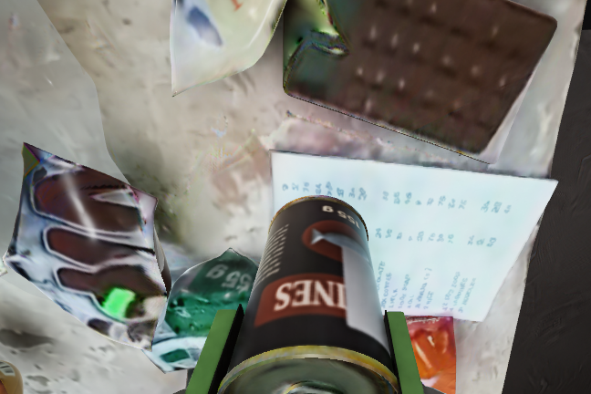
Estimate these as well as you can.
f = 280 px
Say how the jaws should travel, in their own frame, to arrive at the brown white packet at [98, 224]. Move the gripper 12.5 centimetres to the left, 0.5 centimetres up and 5.8 centimetres forward.
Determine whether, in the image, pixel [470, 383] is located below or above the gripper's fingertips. Pixel [470, 383] appears below the gripper's fingertips in the image.
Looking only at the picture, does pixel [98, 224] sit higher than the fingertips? Yes.
